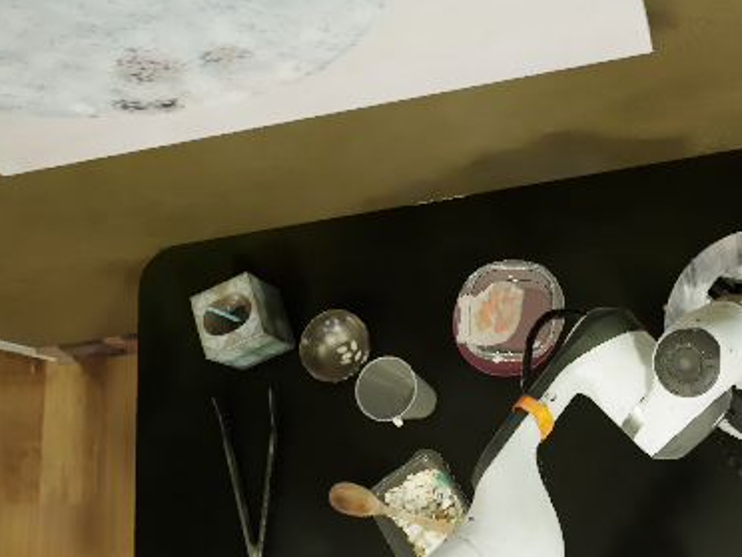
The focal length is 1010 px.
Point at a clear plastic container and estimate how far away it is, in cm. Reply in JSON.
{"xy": [529, 278], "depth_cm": 167.7}
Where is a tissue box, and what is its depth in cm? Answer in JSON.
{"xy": [264, 342], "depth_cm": 170.0}
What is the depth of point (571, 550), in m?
1.583
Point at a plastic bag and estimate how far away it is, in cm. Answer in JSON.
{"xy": [485, 314], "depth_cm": 164.2}
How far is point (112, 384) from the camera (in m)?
2.622
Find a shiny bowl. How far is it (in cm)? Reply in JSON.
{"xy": [320, 366], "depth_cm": 173.6}
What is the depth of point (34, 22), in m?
1.025
